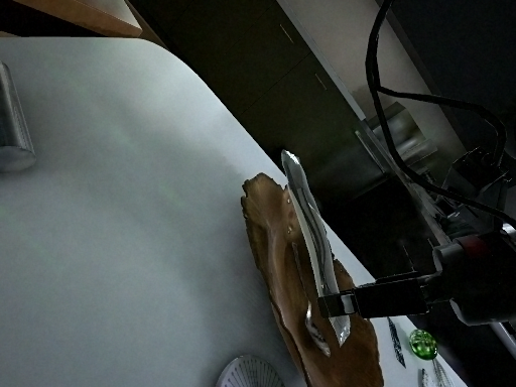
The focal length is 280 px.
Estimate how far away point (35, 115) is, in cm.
24.0
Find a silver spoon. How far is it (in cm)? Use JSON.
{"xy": [311, 327], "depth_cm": 36.8}
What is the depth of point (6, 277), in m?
0.17
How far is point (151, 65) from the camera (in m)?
0.44
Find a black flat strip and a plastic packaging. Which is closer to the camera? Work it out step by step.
Black flat strip: at (396, 341), depth ~ 61.5 cm
Plastic packaging: at (294, 180), depth ~ 34.4 cm
Comparison: 34.4 < 61.5
Closer: plastic packaging
